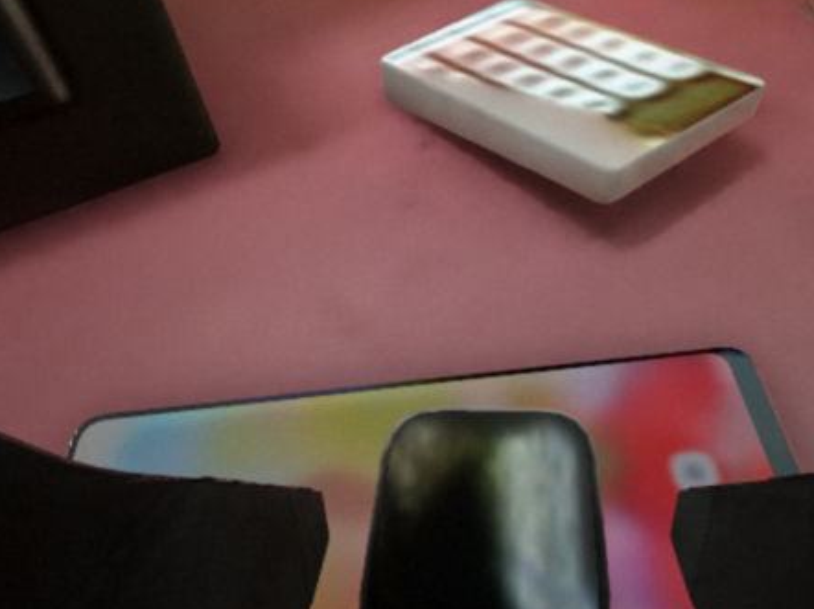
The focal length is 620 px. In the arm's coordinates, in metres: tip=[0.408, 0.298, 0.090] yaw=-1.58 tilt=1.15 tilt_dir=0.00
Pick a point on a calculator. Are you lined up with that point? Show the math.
Calculator: pixel (573, 107)
Where the gripper would land if it went straight down: (498, 491)
Offset right in the picture ≈ 0.024 m
Offset up in the picture ≈ 0.128 m
Picture right, in the arm's axes = (cos(yaw), sin(yaw)) = (cos(-1.58), sin(-1.58)) = (-0.009, -1.000)
Picture up, in the arm's axes = (-sin(yaw), cos(yaw)) = (1.000, -0.009)
Move = offset right * picture right + offset up * picture up = 0.024 * (-0.009, -1.000) + 0.128 * (1.000, -0.009) = (0.128, -0.025) m
Goal = tip + move = (0.408, 0.298) + (0.128, -0.025) = (0.536, 0.273) m
Distance to move = sqrt(0.128^2 + (-0.025)^2) = 0.130 m
Lined up (within 0.02 m)? 0.130 >= 0.02, so no
